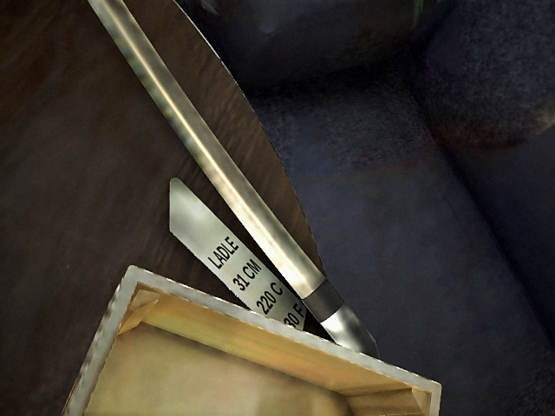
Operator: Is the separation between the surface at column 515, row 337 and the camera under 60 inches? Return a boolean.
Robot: True
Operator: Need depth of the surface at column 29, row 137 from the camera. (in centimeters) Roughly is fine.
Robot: 26
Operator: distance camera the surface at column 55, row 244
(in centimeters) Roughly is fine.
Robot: 25
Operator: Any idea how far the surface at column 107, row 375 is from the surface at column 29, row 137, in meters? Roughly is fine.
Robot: 0.12
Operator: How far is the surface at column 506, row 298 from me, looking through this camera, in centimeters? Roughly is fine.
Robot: 118
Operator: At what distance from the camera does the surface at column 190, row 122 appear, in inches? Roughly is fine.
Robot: 10
